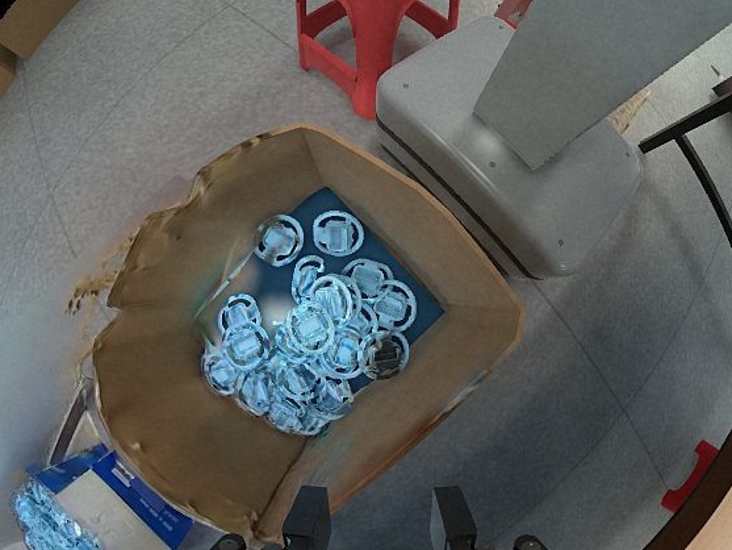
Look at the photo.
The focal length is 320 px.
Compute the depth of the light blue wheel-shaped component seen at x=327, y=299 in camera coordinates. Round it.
60 centimetres
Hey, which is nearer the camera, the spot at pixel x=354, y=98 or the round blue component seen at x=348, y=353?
the round blue component seen at x=348, y=353
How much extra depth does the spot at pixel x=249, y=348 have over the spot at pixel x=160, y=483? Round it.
28 centimetres
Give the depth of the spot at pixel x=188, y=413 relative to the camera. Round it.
56 centimetres
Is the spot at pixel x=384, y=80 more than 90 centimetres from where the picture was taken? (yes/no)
no
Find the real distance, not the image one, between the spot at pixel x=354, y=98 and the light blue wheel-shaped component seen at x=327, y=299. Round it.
53 centimetres
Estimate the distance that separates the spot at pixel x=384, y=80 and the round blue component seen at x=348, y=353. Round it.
53 centimetres
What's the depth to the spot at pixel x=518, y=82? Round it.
36 centimetres
